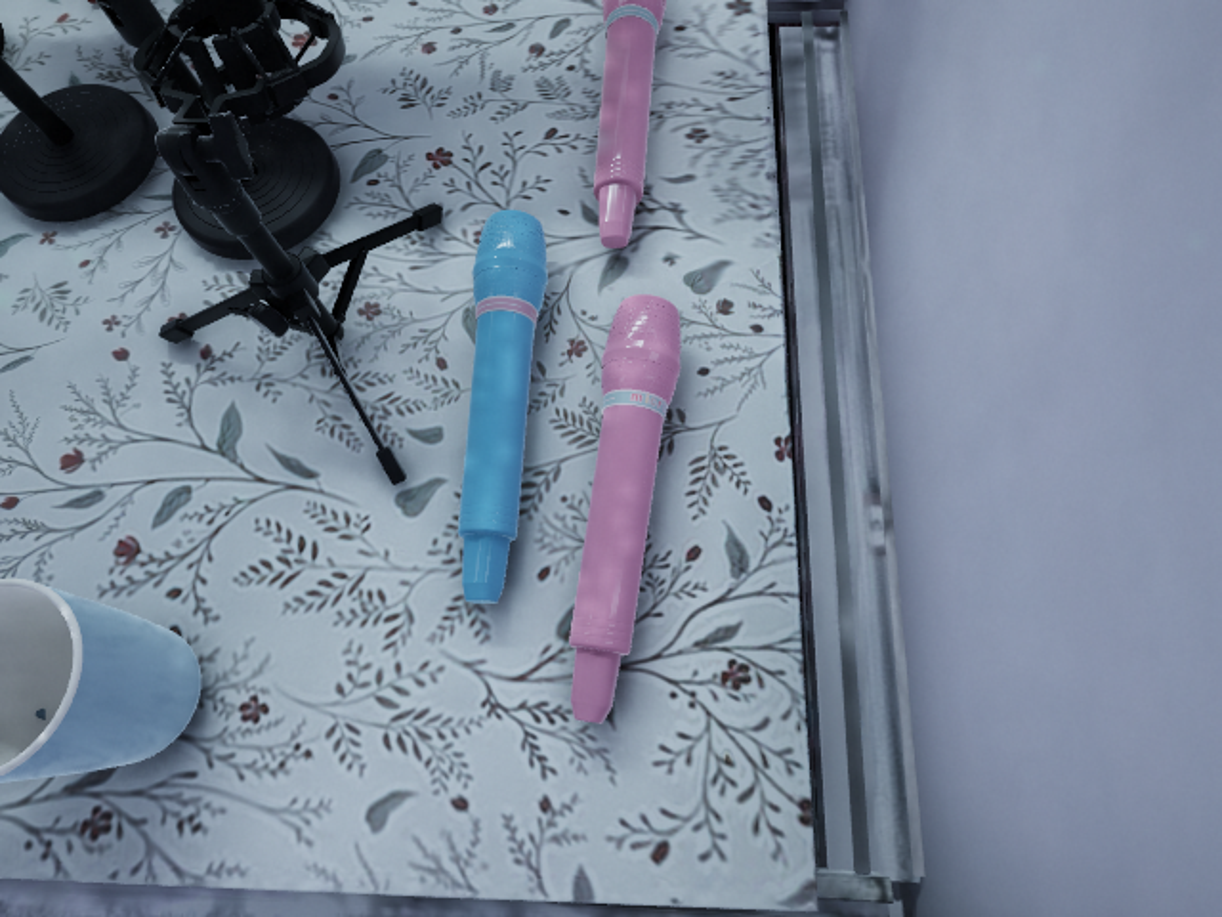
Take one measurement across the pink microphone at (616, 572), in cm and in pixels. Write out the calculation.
Real size ≈ 23.3 cm
Endpoints: (599, 723), (648, 294)
Size in pixels = √((648 - 599)² + (723 - 294)²) = 432 px
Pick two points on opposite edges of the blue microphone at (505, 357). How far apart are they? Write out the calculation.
Real size ≈ 23.3 cm
Endpoints: (492, 603), (513, 210)
Size in pixels = √((513 - 492)² + (603 - 210)²) = 394 px
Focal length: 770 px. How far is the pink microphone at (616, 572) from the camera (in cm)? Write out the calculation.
Distance from the camera = focal length · real size / size in pixels = 770 · 23.3 / 432 = 41.5 cm
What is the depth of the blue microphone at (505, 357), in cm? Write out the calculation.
Distance from the camera = focal length · real size / size in pixels = 770 · 23.3 / 394 = 45.5 cm
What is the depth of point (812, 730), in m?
0.459
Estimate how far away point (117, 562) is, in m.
0.450
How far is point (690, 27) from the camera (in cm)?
56.8
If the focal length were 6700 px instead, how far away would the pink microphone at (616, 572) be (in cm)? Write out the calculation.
Distance from the camera = focal length · real size / size in pixels = 6700 · 23.3 / 432 = 361.4 cm
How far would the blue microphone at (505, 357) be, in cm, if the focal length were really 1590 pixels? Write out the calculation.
Distance from the camera = focal length · real size / size in pixels = 1590 · 23.3 / 394 = 94.0 cm
